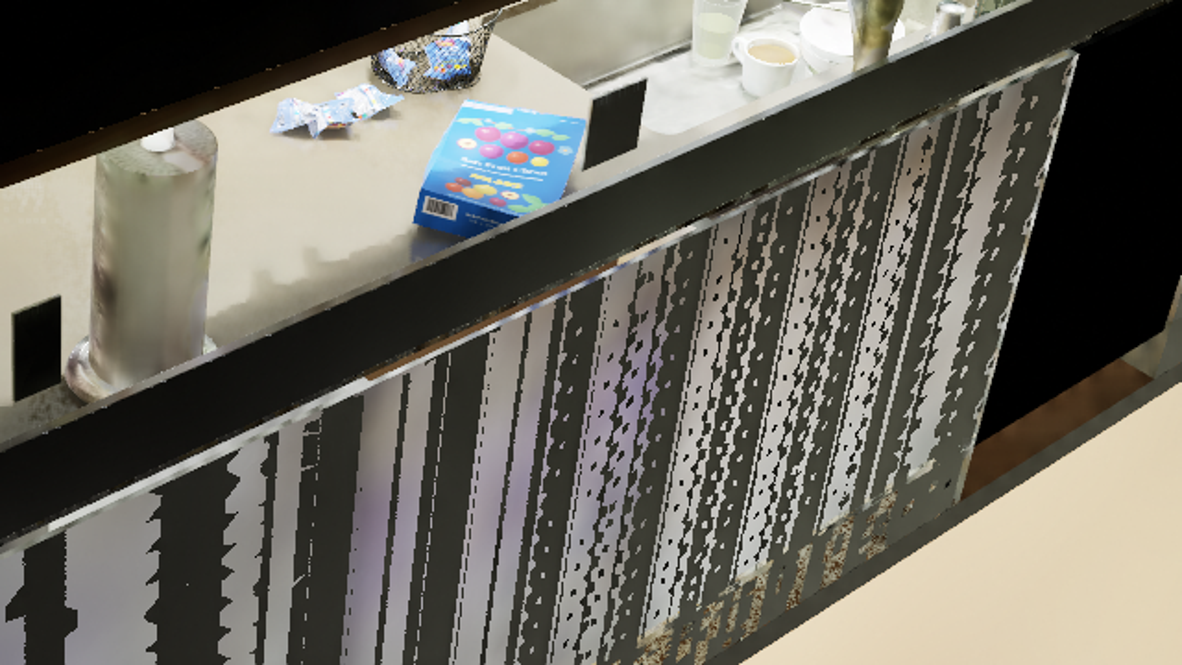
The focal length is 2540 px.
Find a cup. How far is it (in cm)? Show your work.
Pixel: (763, 56)
Edges: (742, 67), (796, 67)
Size in pixels = 796 - 742 = 54 px
Real size ~ 8.3 cm
Depth = focal length * real size / size in pixels = 2540 * 8.3 / 54 = 390.4 cm
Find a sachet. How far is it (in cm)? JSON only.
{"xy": [344, 109], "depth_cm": 336.6}
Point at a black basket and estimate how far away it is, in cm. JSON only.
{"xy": [477, 69], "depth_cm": 350.5}
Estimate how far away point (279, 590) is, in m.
3.073
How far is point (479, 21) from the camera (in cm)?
354.3
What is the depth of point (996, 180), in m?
3.929
